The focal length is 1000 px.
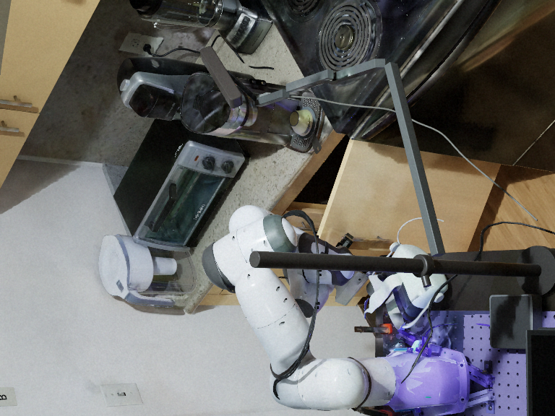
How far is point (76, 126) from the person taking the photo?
3137mm

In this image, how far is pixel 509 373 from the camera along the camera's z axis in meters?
2.227

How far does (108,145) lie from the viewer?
3264mm

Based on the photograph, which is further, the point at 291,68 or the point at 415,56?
the point at 291,68

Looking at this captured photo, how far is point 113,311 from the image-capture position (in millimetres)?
2923

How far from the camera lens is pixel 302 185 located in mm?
2835

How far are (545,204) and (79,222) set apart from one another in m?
1.449

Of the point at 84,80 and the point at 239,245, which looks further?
the point at 84,80

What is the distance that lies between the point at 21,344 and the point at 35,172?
0.687 m

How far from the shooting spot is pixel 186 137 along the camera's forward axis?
275.5 cm

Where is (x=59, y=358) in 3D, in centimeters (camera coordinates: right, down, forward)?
(-59.0, 40.8, 270.1)

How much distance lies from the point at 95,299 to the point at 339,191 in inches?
30.96

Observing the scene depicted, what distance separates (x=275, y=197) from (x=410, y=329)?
0.559m

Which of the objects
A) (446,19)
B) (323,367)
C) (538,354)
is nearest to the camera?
(538,354)

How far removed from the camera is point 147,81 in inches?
101.96

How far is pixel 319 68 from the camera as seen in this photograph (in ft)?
8.453

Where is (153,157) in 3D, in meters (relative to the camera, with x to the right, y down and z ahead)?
(-0.357, -0.145, 2.873)

